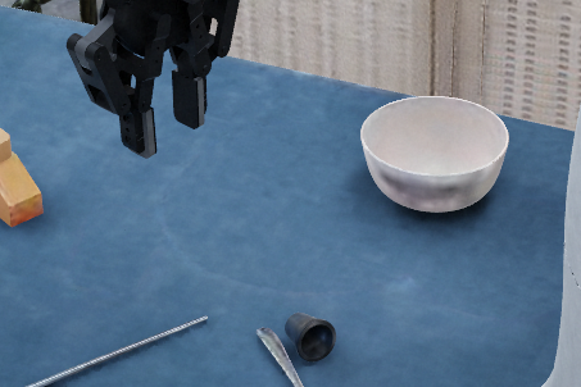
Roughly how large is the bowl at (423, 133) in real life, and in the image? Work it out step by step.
Actual span ~ 11.0 cm
Edge pixels: (364, 154), (505, 154)
Span in pixels = 505 - 364 = 141 px
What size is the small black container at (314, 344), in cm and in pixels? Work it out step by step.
Actual span ~ 3.7 cm
Edge pixels: (284, 330), (333, 345)
Span in pixels = sqrt((333 - 284)**2 + (345 - 330)**2) = 51 px
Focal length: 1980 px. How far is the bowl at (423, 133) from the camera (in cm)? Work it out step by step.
Depth = focal length * actual span / span in pixels = 1980 * 11.0 / 141 = 154.5 cm
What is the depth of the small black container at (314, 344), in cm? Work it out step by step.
Depth = focal length * actual span / span in pixels = 1980 * 3.7 / 51 = 143.6 cm
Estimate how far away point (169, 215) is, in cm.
158.9
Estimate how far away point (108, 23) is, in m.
1.207
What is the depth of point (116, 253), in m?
1.548
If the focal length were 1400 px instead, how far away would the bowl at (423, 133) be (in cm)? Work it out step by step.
Depth = focal length * actual span / span in pixels = 1400 * 11.0 / 141 = 109.2 cm
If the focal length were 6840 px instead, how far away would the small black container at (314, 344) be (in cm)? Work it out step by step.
Depth = focal length * actual span / span in pixels = 6840 * 3.7 / 51 = 496.2 cm
